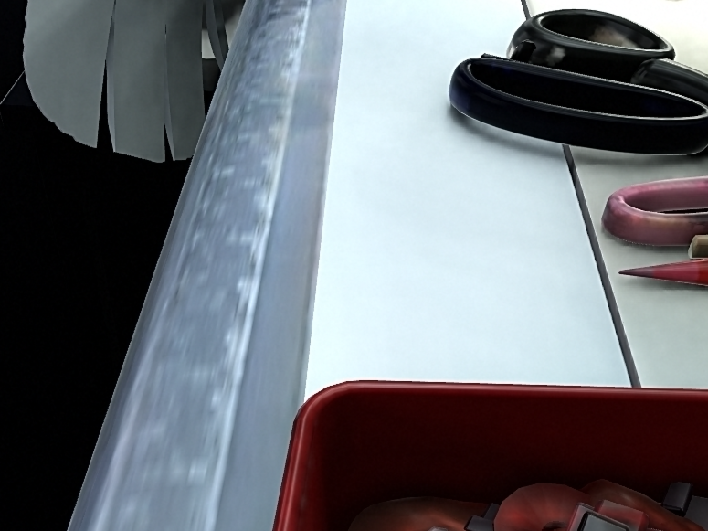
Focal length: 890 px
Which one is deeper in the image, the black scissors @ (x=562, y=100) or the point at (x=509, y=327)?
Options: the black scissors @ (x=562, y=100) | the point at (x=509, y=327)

the black scissors @ (x=562, y=100)

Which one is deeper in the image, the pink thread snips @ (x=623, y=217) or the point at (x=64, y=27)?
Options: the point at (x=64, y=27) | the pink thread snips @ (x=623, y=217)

the point at (x=64, y=27)

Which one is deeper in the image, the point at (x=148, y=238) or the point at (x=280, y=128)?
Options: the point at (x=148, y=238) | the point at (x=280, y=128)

the point at (x=148, y=238)

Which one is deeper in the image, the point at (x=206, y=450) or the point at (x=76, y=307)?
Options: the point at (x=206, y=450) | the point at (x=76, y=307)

the point at (x=76, y=307)

